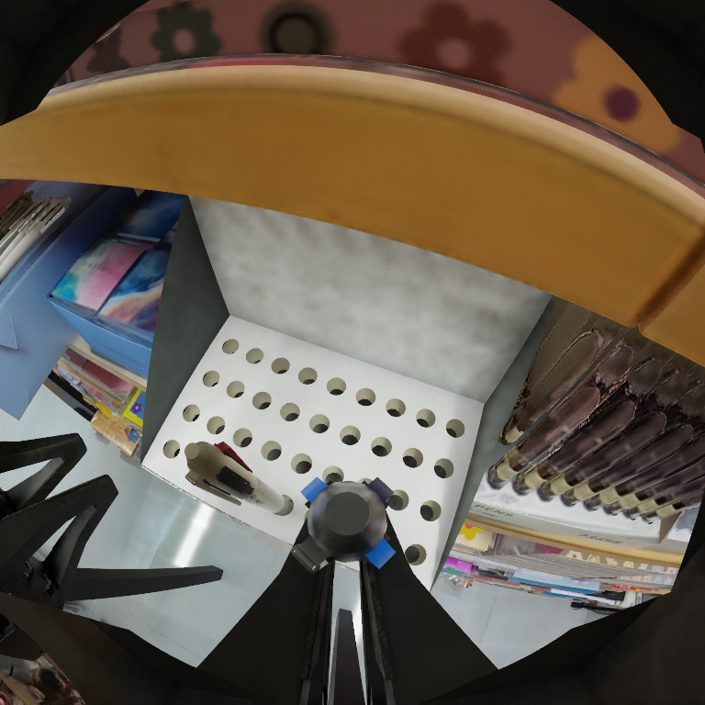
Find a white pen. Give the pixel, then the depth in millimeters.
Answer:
[52, 209], 218 millimeters

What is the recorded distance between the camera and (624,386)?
13.3 centimetres

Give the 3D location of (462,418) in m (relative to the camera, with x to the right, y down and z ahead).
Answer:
(0.065, 0.039, 0.209)

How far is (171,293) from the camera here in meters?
0.180

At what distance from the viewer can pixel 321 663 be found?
0.222 ft

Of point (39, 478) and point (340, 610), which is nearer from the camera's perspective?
point (39, 478)

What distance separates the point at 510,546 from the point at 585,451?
26.2 centimetres

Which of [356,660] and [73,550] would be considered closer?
[73,550]

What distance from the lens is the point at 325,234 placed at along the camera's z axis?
15.8 cm

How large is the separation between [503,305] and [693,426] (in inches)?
4.93

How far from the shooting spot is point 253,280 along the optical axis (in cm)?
20.2

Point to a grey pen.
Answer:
(342, 524)

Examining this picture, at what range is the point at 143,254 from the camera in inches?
8.91

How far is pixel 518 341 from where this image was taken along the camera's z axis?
167 millimetres

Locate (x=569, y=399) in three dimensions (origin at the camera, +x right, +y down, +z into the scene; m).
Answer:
(0.081, 0.018, 0.119)

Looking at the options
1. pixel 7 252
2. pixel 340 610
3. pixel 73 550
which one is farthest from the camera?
pixel 340 610

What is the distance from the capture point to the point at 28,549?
87 mm

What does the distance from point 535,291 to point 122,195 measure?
33.5 centimetres

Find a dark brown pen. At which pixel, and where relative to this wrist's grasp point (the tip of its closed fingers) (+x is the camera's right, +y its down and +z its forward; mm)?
[567,366], offset (91, -38, 35)

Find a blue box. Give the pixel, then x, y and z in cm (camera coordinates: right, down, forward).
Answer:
[106,342], at (-18.1, -0.7, 22.6)

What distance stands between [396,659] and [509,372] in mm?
159
